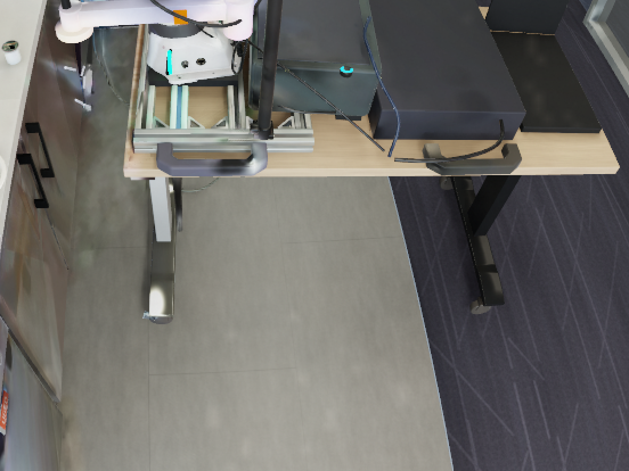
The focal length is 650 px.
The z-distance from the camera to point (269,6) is 1.1 m.
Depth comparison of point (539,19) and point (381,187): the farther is point (381,187).
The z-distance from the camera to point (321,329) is 2.1 m.
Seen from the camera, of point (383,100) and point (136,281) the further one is point (136,281).
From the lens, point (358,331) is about 2.1 m away.
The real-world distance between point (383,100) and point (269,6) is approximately 0.4 m.
